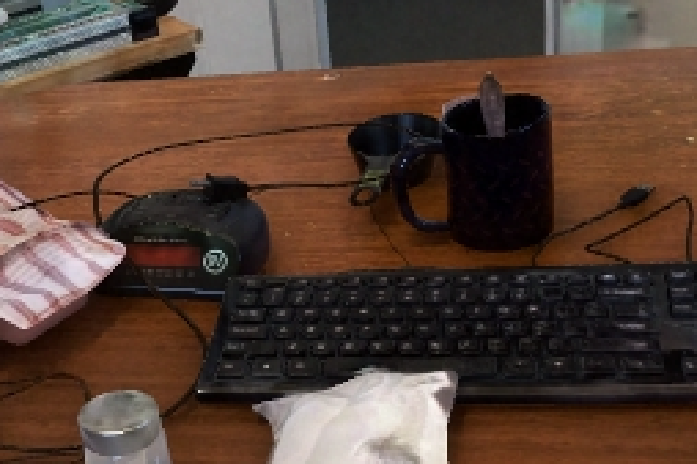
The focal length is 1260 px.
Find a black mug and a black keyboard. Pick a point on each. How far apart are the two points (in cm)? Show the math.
Black mug: at (481, 190), depth: about 92.4 cm
Black keyboard: at (325, 339), depth: about 84.4 cm
Difference across the image: about 16.4 cm
Depth difference = 92.4 - 84.4 = 8.0 cm
Distance = sqrt(difference across the image^2 + depth difference^2) = sqrt(16.4^2 + 8.0^2) = 18.2 cm
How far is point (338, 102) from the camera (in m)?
1.261
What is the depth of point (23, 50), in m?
1.520
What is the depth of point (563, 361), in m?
0.782
